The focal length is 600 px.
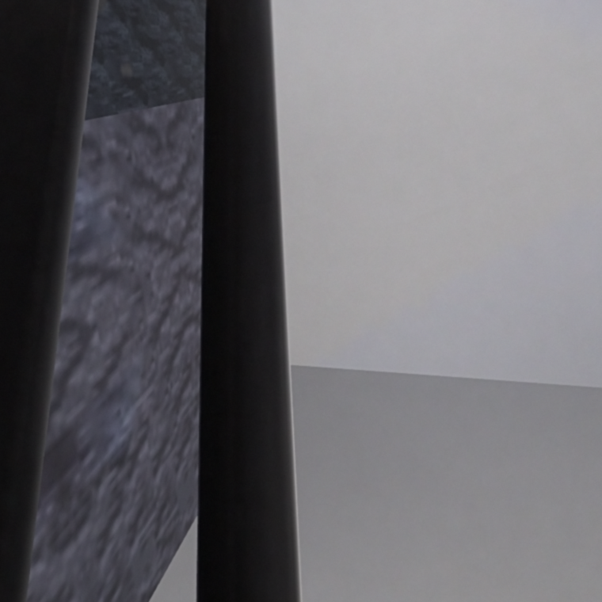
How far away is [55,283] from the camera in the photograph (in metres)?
0.13

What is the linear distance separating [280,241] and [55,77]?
0.08 m

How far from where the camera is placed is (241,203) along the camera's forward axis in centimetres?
11.8

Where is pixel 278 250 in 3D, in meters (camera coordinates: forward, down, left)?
(0.117, -0.010, 0.005)

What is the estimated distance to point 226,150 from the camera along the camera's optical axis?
0.408ft

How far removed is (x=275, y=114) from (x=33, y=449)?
0.09 meters

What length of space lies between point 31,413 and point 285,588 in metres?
0.06

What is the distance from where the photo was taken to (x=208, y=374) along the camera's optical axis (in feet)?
0.34

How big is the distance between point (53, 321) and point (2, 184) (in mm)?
39

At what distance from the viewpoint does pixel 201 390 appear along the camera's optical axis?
10.4cm

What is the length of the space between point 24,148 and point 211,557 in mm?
107

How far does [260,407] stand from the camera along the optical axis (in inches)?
3.89

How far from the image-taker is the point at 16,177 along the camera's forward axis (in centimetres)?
14.0

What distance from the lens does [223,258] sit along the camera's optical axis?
112 mm

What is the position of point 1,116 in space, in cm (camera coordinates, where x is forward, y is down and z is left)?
(15.1, -4.6, 7.6)

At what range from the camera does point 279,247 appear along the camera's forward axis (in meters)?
0.12

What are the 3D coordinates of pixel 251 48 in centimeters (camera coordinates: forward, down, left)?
(13.8, -5.6, 1.2)
